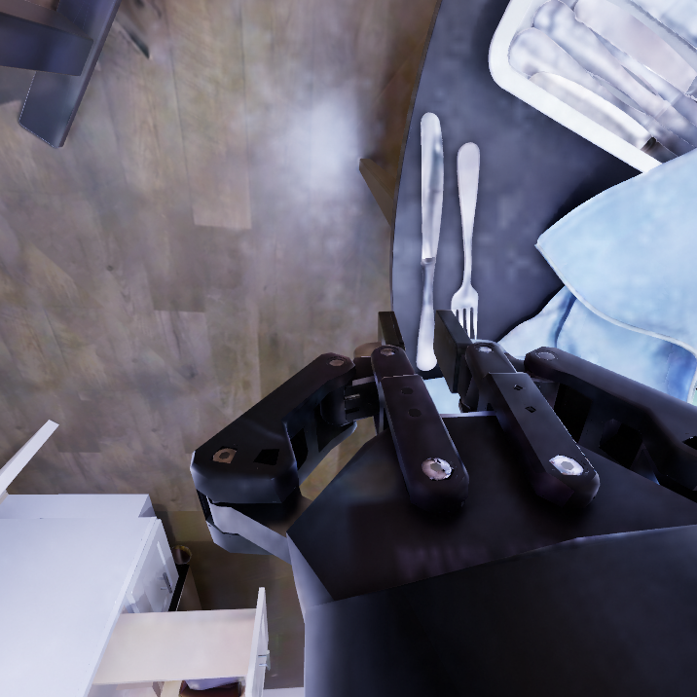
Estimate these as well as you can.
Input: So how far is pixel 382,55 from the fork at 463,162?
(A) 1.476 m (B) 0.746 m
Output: (B) 0.746 m
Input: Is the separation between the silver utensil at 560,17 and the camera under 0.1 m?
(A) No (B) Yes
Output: (A) No
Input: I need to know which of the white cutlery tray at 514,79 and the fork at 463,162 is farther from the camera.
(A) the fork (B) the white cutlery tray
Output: (A) the fork
